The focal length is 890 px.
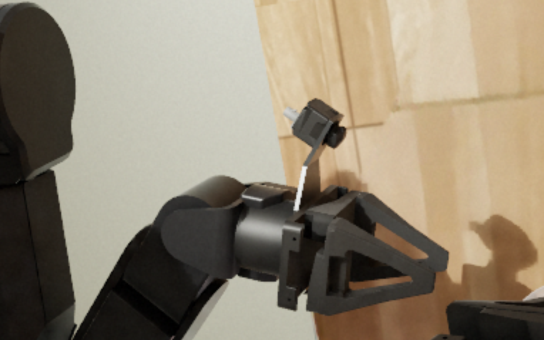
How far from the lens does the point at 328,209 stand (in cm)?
62.4

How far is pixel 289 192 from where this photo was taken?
2.156ft

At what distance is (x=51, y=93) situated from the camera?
72.1 centimetres

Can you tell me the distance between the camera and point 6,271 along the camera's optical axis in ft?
2.334

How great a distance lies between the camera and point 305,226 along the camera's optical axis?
615 mm

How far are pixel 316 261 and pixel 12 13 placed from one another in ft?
0.965

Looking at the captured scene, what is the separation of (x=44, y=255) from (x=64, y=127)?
106 mm

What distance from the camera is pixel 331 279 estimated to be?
23.92 inches

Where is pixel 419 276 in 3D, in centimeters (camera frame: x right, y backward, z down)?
(10.0, -59.4, 7.2)

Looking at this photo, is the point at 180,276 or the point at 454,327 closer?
the point at 454,327

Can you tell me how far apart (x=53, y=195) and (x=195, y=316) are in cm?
16.4

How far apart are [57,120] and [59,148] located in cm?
2.3

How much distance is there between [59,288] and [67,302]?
1.8cm

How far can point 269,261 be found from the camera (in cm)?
63.5

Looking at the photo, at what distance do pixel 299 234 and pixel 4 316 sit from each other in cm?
27.4

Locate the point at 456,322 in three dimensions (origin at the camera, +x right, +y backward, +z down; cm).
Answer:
(8.7, -41.4, 7.2)

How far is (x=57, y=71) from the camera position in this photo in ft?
2.395

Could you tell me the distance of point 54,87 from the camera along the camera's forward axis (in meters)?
0.725

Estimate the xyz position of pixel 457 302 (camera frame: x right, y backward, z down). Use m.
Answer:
(0.087, -0.412, 0.062)
